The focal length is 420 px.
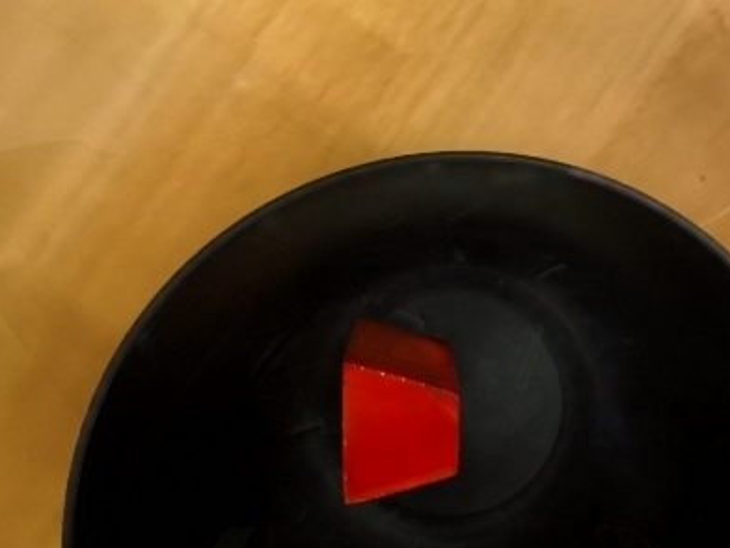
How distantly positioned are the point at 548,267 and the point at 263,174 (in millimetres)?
108

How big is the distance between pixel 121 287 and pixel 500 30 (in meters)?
0.17

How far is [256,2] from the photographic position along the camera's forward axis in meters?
0.15

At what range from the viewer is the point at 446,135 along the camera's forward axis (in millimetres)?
146

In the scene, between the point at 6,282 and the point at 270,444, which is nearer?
the point at 270,444

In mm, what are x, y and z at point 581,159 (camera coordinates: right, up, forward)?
(84, 45, 138)

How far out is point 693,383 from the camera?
11.7 cm

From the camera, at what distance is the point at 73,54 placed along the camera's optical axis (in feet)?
0.54

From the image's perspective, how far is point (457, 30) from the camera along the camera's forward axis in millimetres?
138

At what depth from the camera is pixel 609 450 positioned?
5.83 inches

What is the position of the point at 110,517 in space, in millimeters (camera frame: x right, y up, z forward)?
(-54, -52, 122)

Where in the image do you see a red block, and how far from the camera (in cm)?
(377,424), 12.2 cm

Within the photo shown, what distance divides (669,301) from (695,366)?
0.02 metres

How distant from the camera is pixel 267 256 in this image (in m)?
0.12

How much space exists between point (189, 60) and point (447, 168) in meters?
0.12

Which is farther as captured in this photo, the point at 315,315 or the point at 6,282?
the point at 6,282

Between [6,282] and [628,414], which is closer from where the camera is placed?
[628,414]

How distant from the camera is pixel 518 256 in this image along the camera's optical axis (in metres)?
0.14
